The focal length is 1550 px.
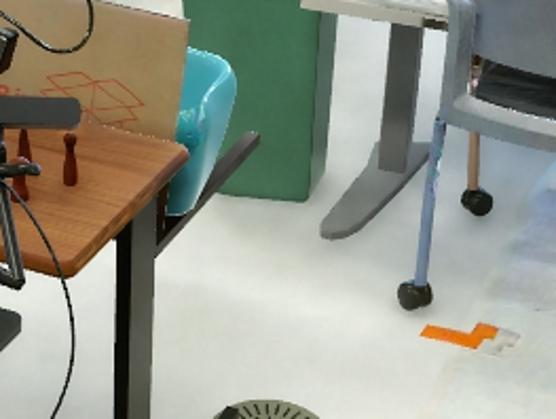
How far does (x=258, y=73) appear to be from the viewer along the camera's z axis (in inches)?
130.29

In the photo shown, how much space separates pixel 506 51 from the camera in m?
2.915

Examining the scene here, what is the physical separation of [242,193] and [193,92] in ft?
3.849

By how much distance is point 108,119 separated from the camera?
2147mm

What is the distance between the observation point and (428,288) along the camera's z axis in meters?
3.113

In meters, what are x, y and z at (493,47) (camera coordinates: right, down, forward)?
(0.411, -0.308, 2.927)

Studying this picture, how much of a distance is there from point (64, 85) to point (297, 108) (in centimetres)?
124.6

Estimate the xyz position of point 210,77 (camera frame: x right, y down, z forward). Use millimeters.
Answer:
(-101, -197, 2300)

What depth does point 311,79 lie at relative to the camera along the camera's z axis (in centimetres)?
331.6

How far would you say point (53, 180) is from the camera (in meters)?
1.990

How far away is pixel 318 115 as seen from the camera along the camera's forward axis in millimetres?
3411

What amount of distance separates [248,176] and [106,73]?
1.344 metres

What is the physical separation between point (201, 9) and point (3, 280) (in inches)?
70.83

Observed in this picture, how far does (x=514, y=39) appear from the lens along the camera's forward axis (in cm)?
290.7

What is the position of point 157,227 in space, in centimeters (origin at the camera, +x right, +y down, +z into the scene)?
(-16.7, 2.5, 215.4)

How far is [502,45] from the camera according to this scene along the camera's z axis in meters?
2.919
